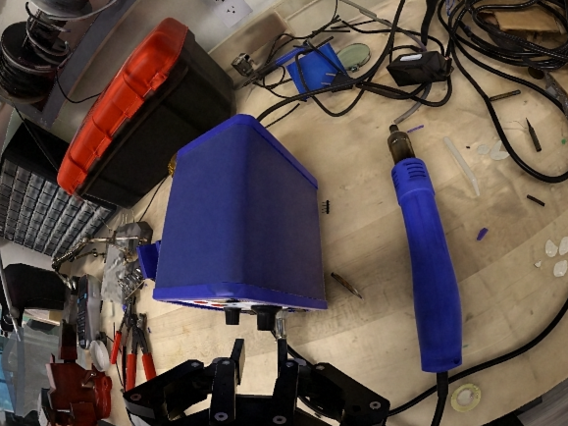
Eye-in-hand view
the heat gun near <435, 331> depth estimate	14.4 centimeters
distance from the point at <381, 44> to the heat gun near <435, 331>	40.2 centimeters
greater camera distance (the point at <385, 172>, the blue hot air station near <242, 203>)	the point at <385, 172>
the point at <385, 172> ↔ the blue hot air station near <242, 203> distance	17.1 centimeters
